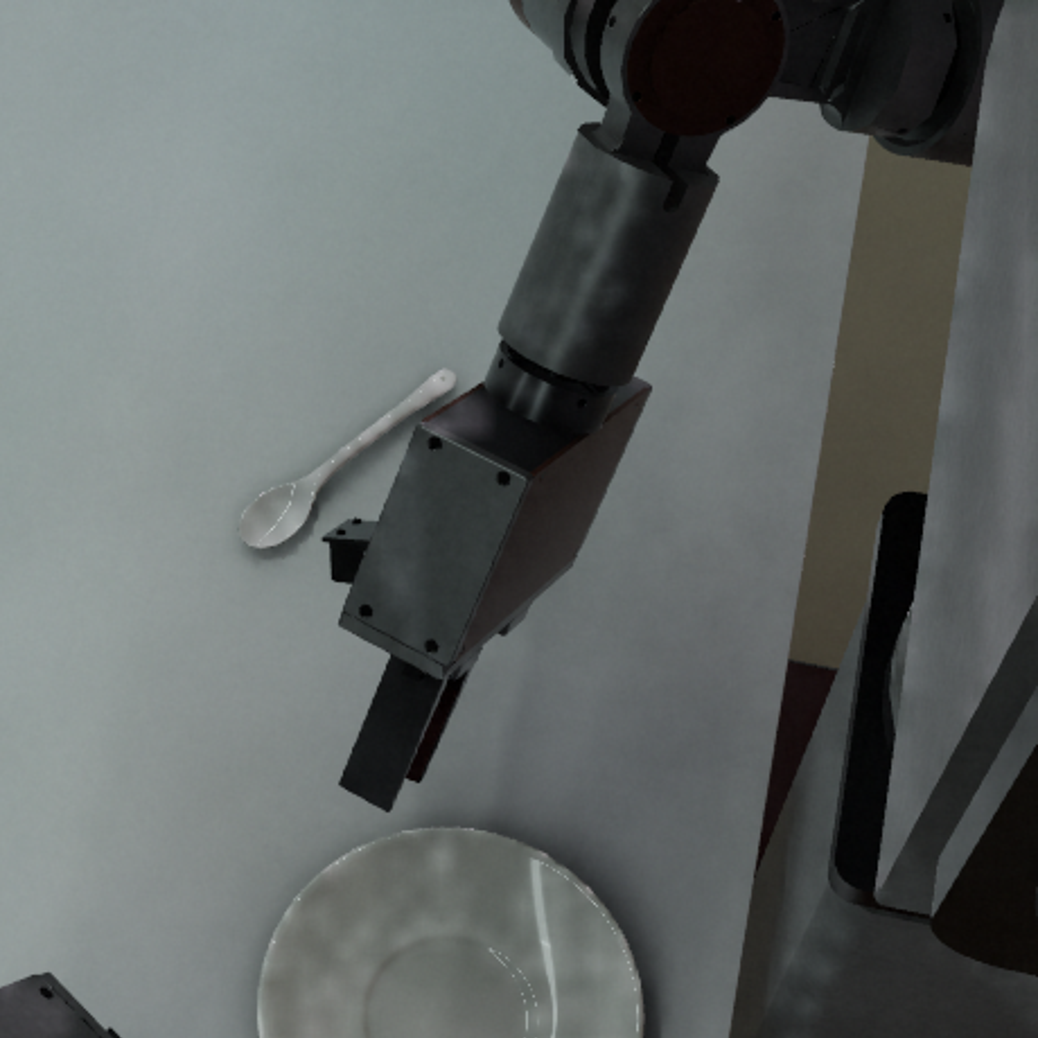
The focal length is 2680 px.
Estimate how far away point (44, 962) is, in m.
1.08
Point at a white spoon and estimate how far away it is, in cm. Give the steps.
Pixel: (269, 513)
Opposite edges: (243, 542), (446, 369)
Size in the image = sqrt((446 - 243)^2 + (542 - 369)^2) = 267 px
Real size: about 12.4 cm
Distance from the camera = focal length * real size / size in the image = 2680 * 12.4 / 267 = 124.5 cm
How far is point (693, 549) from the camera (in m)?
1.15
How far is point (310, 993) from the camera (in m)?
1.05
